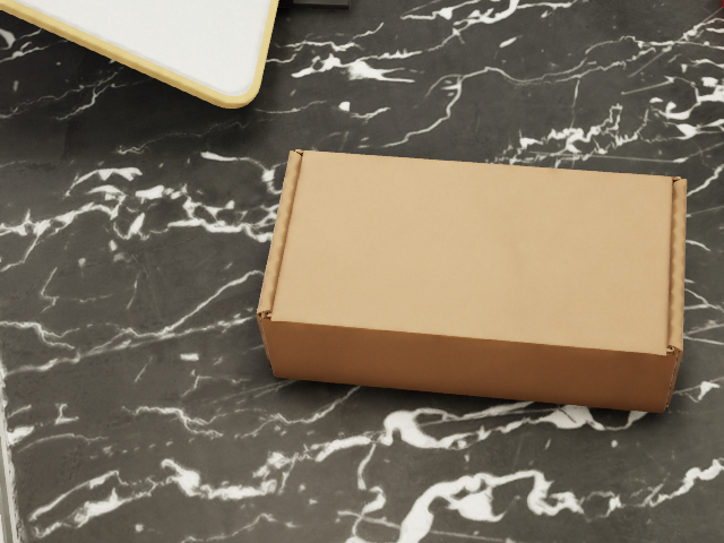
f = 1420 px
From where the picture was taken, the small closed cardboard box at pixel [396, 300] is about 62.5 cm away.
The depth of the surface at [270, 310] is 62.7 cm.
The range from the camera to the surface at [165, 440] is 65.5 cm.
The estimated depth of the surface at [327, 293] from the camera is 62.9 cm.
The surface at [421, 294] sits 62.6 cm from the camera.
